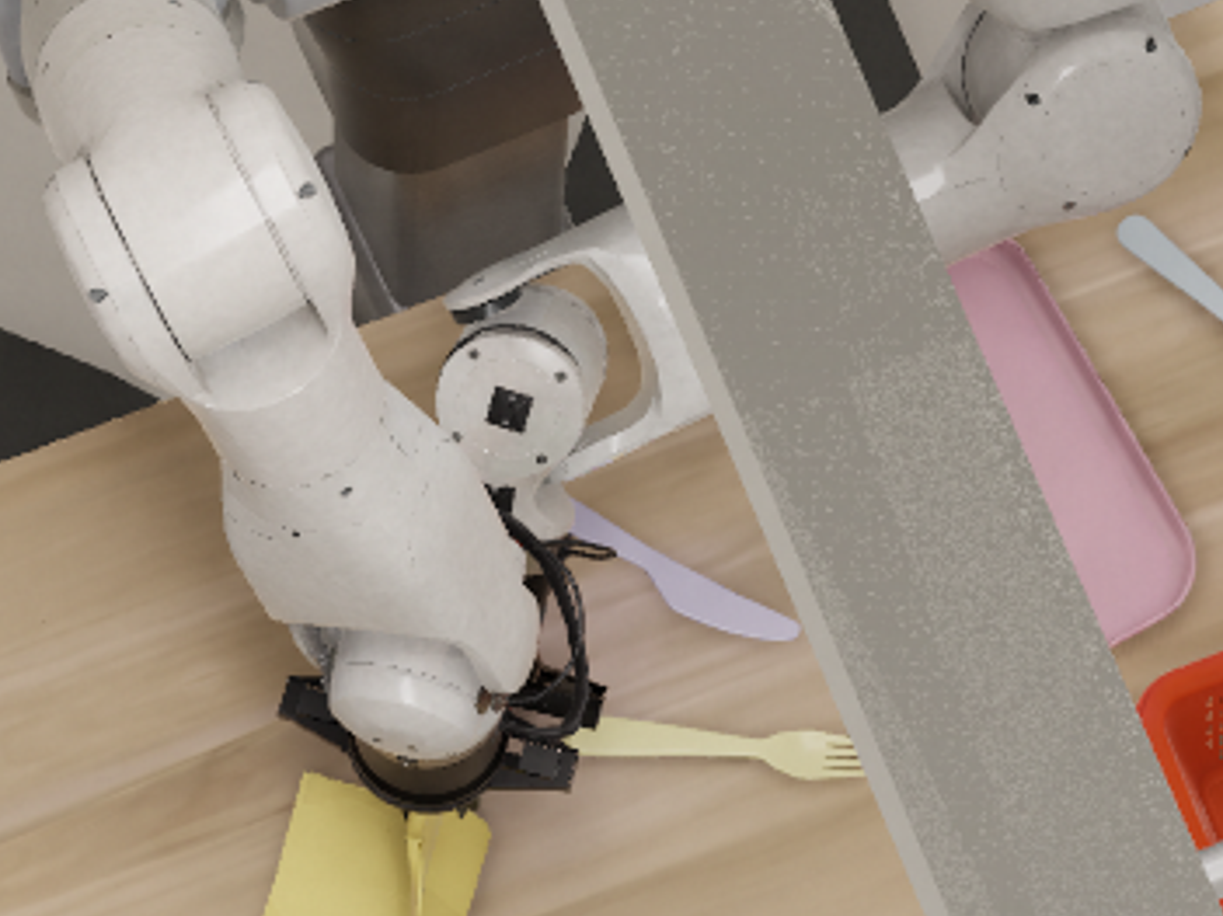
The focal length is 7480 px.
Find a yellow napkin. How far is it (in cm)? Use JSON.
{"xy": [360, 903], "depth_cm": 382.4}
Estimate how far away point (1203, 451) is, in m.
3.92
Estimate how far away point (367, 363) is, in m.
3.30
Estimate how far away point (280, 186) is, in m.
3.19
